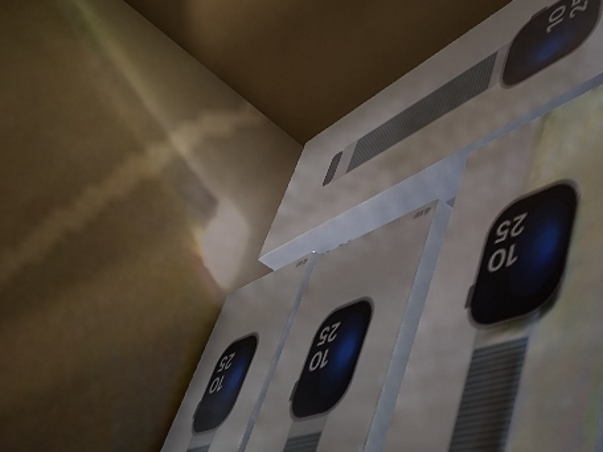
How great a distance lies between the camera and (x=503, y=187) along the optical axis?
0.261 metres

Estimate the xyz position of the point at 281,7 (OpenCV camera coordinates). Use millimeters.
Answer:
(-10, -102, 400)

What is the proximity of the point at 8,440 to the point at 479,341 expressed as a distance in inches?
7.97

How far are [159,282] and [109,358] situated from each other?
0.044 m

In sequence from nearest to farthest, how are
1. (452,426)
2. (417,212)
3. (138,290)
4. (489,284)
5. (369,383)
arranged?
(452,426) < (489,284) < (369,383) < (417,212) < (138,290)

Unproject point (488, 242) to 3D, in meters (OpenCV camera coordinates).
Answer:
(0.055, 0.005, 0.250)

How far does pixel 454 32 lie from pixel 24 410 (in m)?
0.240

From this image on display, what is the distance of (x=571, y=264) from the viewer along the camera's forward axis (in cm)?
21.2

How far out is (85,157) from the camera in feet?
1.282

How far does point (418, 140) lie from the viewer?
33.2 centimetres

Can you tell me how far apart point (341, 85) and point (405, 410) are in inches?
8.94

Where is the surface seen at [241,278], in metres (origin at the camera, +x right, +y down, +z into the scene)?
(-0.030, 0.026, 0.428)

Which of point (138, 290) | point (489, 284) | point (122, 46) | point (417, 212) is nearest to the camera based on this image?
point (489, 284)

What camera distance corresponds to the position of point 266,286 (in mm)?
380

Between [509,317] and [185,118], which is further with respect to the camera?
[185,118]

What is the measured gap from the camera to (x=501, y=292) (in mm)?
231

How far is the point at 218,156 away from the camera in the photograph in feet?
1.446

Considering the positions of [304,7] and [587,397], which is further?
[304,7]

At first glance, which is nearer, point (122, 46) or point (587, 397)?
point (587, 397)

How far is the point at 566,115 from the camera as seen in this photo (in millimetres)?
253

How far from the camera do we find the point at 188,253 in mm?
412

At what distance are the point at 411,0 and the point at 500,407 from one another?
218 mm

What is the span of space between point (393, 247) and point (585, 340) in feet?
0.368
